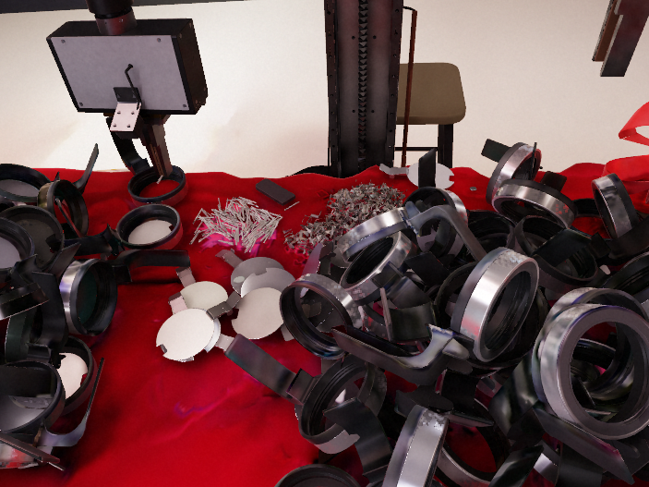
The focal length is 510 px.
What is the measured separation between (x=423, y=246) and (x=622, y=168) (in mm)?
264

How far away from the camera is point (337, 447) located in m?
0.343

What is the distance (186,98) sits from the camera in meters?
0.514

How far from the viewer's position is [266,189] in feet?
2.048

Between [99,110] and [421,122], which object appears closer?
[99,110]

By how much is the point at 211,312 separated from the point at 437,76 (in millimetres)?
1150

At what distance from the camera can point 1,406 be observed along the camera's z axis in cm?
40.1

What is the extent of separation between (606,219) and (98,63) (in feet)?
1.781

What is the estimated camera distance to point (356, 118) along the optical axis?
1.110 m

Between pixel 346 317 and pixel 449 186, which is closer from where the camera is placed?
pixel 346 317

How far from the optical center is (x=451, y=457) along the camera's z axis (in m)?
0.337

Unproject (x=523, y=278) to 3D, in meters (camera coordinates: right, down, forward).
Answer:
(0.133, 0.024, 0.355)

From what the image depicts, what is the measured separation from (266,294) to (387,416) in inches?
7.05

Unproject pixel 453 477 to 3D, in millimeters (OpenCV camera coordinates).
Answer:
(83, 152, 339)

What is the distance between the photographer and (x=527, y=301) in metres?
0.353

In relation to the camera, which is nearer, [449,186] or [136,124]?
[136,124]

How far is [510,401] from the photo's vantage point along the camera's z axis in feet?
1.052
